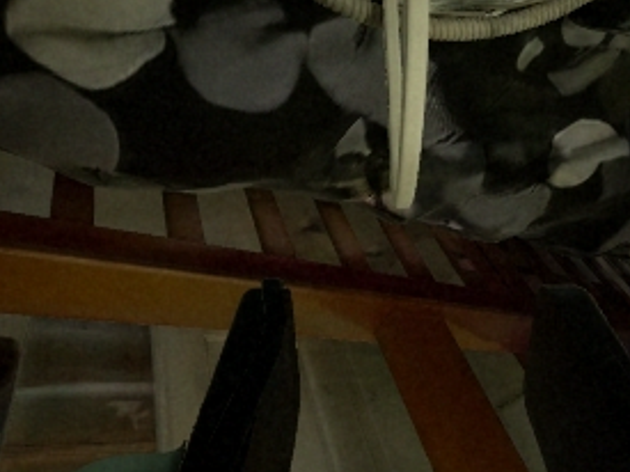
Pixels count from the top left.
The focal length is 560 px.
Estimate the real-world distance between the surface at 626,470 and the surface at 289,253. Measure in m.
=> 0.56
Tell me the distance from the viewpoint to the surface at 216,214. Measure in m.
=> 1.62
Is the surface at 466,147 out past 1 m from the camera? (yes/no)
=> no
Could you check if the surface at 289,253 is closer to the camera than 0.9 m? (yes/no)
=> yes
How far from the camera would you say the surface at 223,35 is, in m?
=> 0.45
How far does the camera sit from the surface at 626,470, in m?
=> 0.05
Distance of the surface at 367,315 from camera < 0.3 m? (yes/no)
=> no
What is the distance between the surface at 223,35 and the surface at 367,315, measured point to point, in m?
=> 0.30
